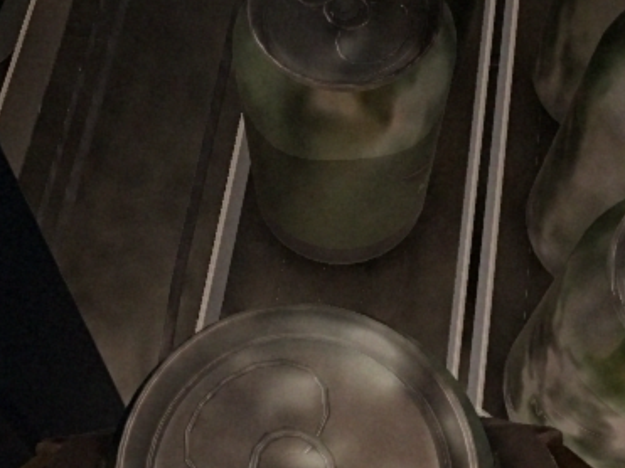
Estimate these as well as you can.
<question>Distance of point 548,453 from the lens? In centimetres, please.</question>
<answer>15.9 cm</answer>
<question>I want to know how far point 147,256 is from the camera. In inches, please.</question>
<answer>17.3 in</answer>
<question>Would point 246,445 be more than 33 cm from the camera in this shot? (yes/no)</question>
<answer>No</answer>
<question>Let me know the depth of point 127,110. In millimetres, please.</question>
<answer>487 mm</answer>
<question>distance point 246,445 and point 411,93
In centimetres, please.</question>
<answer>14.0 cm</answer>
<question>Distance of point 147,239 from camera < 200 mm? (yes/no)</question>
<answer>No</answer>
